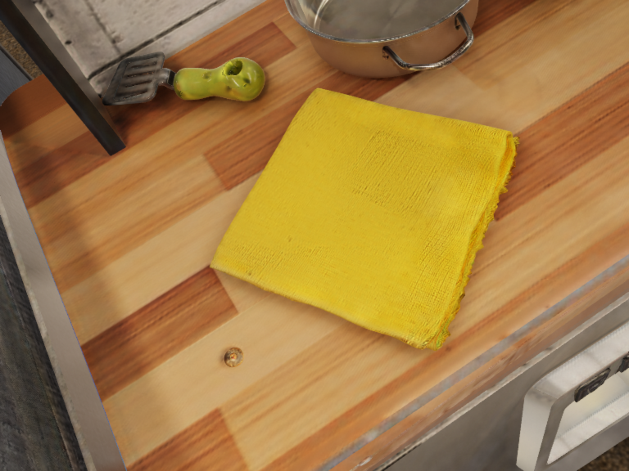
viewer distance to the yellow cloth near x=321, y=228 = 27 centimetres
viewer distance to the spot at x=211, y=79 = 33 centimetres
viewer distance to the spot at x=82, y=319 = 29 centimetres
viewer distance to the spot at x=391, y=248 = 26 centimetres
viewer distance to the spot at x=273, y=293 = 27 centimetres
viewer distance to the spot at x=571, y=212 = 26 centimetres
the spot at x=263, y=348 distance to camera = 26 centimetres
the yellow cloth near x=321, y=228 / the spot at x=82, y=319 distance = 11 centimetres
